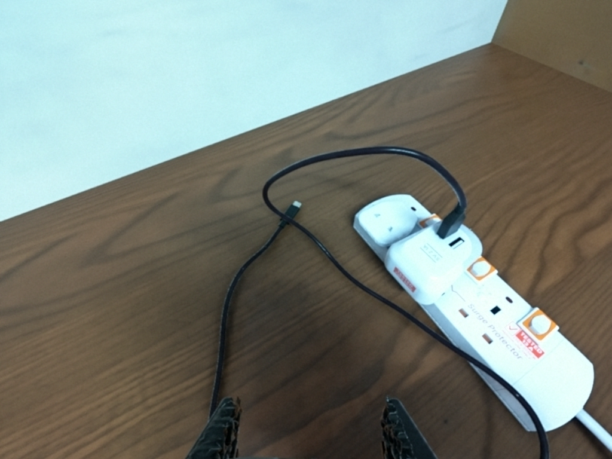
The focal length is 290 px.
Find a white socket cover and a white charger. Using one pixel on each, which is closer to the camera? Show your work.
White socket cover: pixel (382, 228), depth ~ 26.0 cm
White charger: pixel (437, 263), depth ~ 20.7 cm
Comparison: 20.7 < 26.0
Closer to the camera: white charger
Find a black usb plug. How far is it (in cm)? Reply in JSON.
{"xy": [449, 228], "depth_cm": 20.3}
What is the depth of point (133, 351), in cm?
23.7
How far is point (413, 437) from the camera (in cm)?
8.5
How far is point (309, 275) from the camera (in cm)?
26.9
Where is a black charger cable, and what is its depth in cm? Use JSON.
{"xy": [473, 360], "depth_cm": 19.9}
